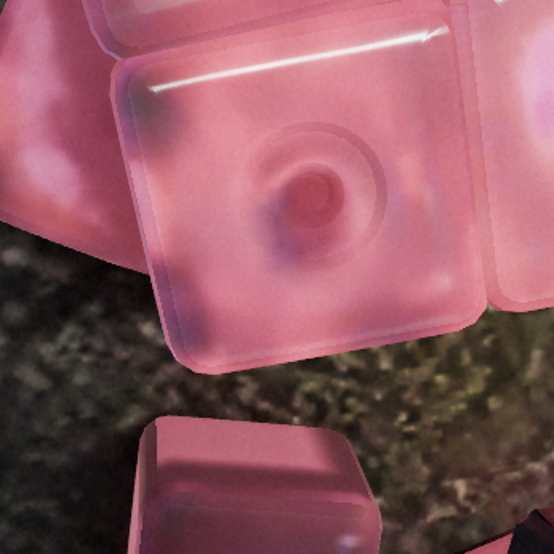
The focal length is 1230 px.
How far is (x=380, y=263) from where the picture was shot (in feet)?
0.649

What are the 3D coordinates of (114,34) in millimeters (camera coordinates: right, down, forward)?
(-25, -37, 185)

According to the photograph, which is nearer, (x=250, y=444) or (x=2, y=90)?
(x=2, y=90)

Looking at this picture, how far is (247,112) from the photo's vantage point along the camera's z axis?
190 mm

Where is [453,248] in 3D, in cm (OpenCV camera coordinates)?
(2.8, -0.4, 19.8)

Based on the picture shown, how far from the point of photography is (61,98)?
0.786 ft

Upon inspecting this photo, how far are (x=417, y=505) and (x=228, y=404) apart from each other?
0.058 meters

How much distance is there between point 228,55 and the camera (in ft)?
0.615

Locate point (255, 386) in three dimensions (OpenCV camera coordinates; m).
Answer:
(-0.006, 0.028, 0.314)

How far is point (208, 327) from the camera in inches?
7.77

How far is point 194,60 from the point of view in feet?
0.614

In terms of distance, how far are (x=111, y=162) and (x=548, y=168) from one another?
0.296 feet

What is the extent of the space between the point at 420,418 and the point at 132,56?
0.162 metres

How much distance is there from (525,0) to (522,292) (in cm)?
4.6

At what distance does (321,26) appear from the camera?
0.619 feet

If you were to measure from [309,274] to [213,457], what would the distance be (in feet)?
0.324

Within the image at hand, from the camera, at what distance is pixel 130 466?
317mm

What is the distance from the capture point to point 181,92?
0.188 metres
